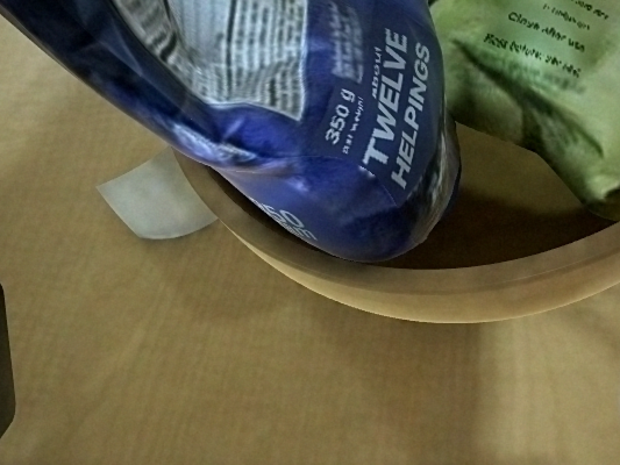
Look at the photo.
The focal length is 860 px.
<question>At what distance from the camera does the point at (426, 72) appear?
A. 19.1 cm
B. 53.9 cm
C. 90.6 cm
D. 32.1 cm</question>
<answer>D.</answer>
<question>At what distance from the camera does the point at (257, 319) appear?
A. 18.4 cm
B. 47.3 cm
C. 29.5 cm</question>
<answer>B.</answer>
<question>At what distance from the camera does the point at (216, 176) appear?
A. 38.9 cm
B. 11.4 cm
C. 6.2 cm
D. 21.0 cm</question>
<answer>A.</answer>
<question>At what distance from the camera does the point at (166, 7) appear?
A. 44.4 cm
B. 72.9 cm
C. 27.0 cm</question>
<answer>C.</answer>
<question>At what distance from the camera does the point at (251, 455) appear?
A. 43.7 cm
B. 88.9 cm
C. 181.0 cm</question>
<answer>A.</answer>
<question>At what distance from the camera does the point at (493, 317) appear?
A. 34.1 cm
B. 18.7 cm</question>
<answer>A.</answer>
